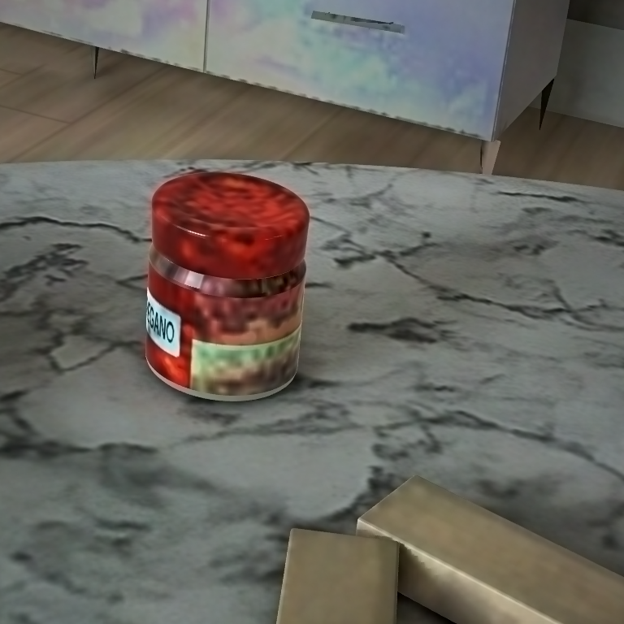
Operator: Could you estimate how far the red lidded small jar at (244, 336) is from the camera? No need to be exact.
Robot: 39 centimetres
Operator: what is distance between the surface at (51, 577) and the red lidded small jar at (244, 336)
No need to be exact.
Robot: 9 centimetres
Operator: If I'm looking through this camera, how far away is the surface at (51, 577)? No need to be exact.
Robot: 33 centimetres
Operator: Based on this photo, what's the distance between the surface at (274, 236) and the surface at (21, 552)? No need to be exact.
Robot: 11 centimetres
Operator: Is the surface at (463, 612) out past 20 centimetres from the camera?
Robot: yes
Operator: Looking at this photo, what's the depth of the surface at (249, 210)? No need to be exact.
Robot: 39 centimetres
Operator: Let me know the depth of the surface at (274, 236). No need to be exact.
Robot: 38 centimetres
